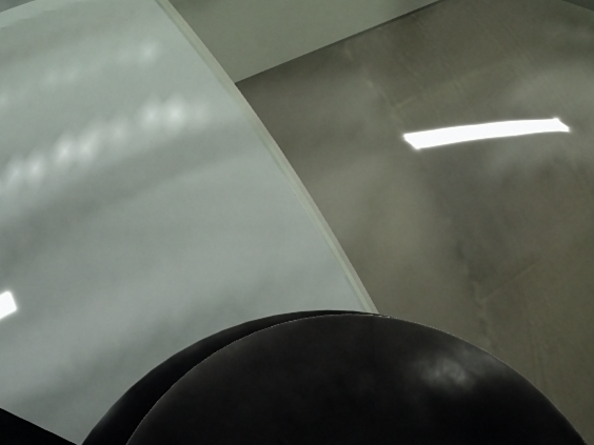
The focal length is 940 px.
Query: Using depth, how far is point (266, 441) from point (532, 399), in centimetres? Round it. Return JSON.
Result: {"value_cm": 2}
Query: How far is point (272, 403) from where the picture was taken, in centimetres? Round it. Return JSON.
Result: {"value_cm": 8}
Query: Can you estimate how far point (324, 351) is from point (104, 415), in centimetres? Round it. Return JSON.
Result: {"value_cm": 3}
